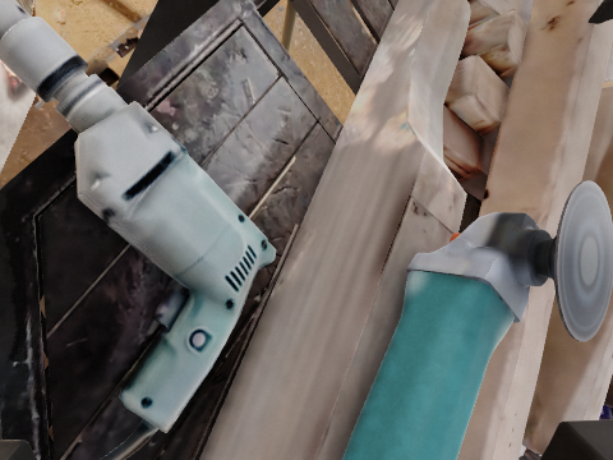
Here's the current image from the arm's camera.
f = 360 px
The camera sees the point at [529, 230] at a depth of 27 centimetres.
The camera sees the electric drill at [127, 185] at a depth of 25 centimetres.
The camera sees the point at [494, 327] at a depth of 26 centimetres.
The camera sees the point at [420, 105] at a depth of 41 centimetres.
The camera sees the point at [355, 257] at a depth of 33 centimetres.
